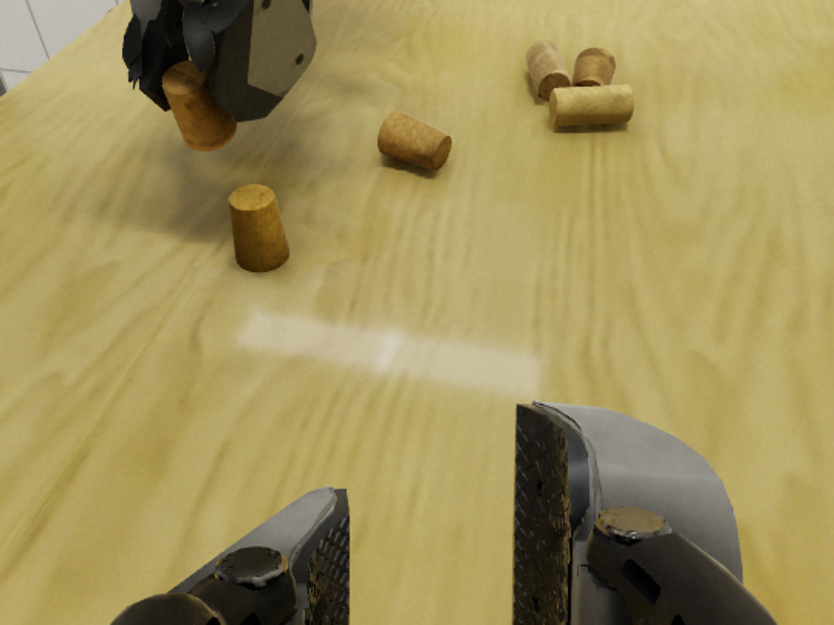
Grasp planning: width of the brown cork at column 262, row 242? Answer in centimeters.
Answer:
2.0 cm.
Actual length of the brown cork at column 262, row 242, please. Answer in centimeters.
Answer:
3.6 cm.
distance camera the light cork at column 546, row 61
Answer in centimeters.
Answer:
39.0 cm.
